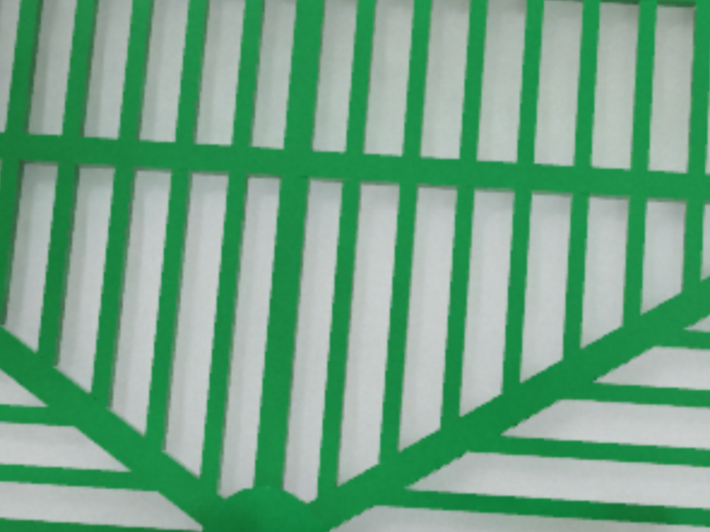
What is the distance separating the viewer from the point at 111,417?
0.138 m

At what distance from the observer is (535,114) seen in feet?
0.453

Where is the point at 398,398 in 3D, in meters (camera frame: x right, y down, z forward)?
(0.004, 0.013, 0.135)

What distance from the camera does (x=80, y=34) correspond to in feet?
0.477

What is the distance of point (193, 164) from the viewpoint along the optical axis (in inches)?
5.57

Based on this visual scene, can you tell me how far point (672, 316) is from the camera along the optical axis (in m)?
0.132

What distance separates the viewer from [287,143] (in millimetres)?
141

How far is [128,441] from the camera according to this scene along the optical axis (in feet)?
0.450

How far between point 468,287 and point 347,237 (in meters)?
0.013

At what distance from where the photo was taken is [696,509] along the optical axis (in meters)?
0.129

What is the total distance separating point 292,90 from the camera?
0.142 meters

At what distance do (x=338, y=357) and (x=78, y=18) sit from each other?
0.045 metres

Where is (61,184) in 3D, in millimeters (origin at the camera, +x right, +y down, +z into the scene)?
(-30, -8, 143)

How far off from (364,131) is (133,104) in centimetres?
2.4

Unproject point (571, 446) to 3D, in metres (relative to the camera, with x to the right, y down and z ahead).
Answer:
(0.021, 0.018, 0.132)

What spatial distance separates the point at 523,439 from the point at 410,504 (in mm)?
13

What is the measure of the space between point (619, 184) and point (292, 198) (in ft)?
0.109
